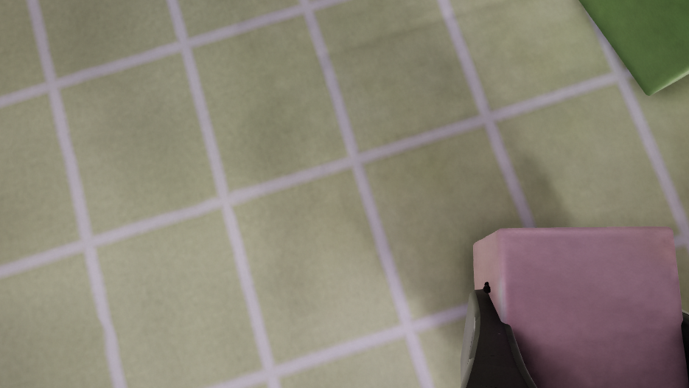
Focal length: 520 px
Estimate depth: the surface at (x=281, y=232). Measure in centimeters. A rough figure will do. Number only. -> 14
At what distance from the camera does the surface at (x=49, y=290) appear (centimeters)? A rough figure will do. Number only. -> 14
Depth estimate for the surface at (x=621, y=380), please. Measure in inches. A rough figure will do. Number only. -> 4
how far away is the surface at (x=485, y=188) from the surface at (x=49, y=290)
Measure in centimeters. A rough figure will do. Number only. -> 12
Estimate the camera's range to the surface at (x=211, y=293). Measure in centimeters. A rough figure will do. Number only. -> 14
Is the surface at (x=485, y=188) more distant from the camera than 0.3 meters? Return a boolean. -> False
